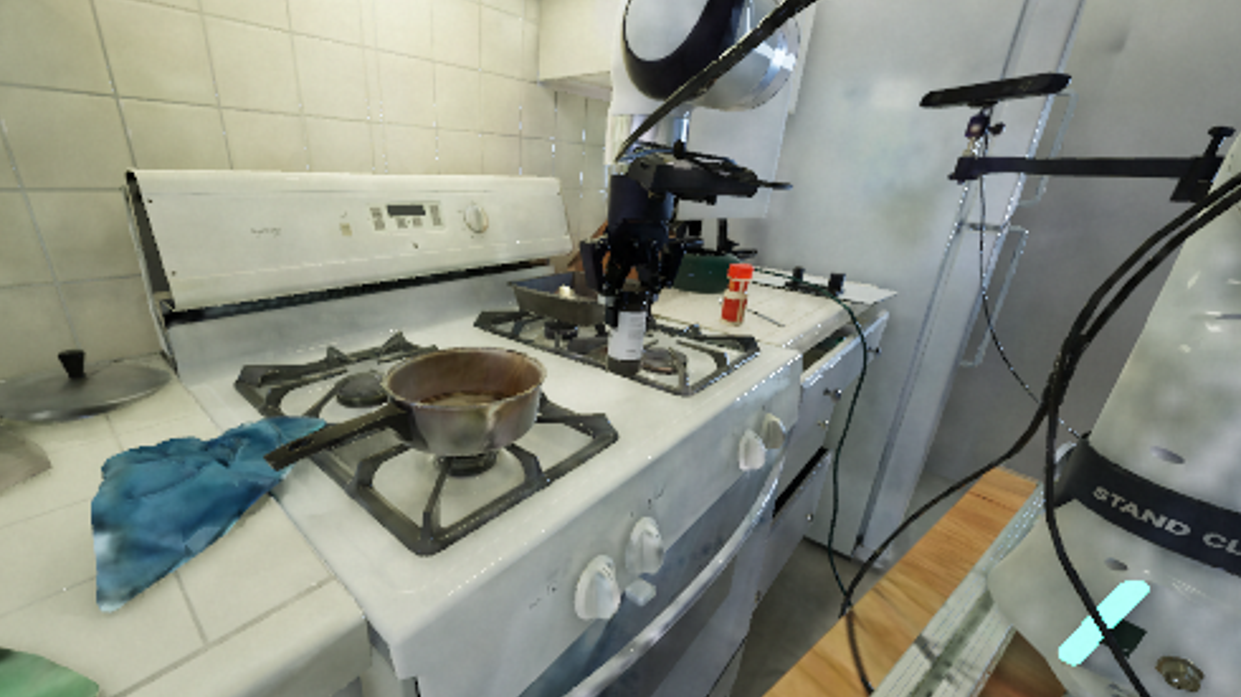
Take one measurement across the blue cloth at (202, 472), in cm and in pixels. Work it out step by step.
Actual size ~ 19.1 cm
Endpoints: (94, 546), (287, 415)
Apparent size = sqrt((287 - 94)**2 + (546 - 415)**2) = 233 px
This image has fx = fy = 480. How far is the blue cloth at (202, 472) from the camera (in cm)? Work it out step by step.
Depth = focal length * actual size / apparent size = 480 * 19.1 / 233 = 39.3 cm
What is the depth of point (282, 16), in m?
0.70
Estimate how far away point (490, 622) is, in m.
0.35
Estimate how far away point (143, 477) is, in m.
0.35
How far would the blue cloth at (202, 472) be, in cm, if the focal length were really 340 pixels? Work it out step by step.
Depth = focal length * actual size / apparent size = 340 * 19.1 / 233 = 27.9 cm
